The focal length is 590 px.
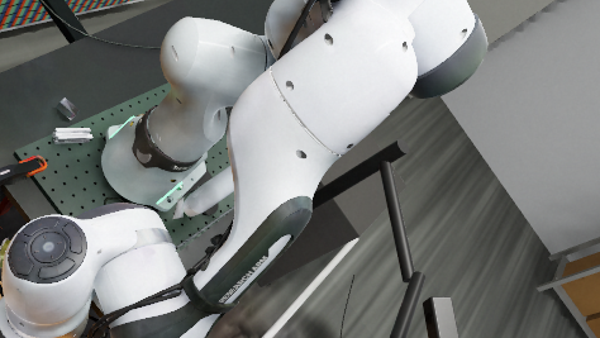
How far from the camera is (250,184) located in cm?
53.7

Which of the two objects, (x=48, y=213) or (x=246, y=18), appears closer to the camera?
(x=48, y=213)

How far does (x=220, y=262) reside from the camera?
0.55m

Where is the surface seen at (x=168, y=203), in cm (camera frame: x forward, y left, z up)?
(108.3, 24.4, -6.3)

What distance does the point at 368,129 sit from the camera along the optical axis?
542 mm

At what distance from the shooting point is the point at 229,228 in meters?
0.61

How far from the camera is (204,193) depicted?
0.96 metres

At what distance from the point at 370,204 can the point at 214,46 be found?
4.451 feet

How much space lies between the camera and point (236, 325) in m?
2.13

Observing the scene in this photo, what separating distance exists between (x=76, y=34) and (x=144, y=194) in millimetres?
423

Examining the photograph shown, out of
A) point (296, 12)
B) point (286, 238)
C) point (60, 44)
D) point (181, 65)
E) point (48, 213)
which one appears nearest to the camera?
point (286, 238)

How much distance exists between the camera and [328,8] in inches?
21.68

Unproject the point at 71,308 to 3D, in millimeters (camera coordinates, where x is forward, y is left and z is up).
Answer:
(573, 227, -139)

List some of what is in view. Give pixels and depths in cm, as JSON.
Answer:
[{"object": "aluminium extrusion offcut", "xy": [70, 137], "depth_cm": 102.6}]

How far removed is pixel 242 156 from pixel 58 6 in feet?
2.90

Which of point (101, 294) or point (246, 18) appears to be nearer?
point (101, 294)

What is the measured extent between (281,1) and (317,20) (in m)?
0.07

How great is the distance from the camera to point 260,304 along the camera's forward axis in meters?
2.25
